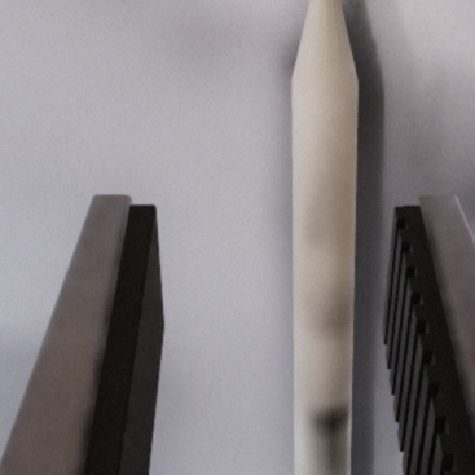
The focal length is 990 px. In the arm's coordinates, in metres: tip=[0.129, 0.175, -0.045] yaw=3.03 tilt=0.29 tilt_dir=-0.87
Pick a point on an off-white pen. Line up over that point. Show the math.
Off-white pen: pixel (330, 414)
Where the gripper would land: (302, 202)
Offset right in the image: about 0.005 m
Offset up in the image: about -0.036 m
Image right, in the arm's axes = (cos(yaw), sin(yaw)) = (cos(3.03), sin(3.03)) = (-0.994, 0.111)
Image up, in the arm's axes = (-sin(yaw), cos(yaw)) = (-0.111, -0.994)
Move = offset right * image right + offset up * image up = 0.005 * (-0.994, 0.111) + (-0.036) * (-0.111, -0.994) = (-0.001, 0.036) m
Target = tip + move = (0.129, 0.175) + (-0.001, 0.036) = (0.128, 0.211) m
Distance to move = sqrt((-0.001)^2 + 0.036^2) = 0.036 m
Lined up already (within 0.02 m)? 0.036 >= 0.02, so no
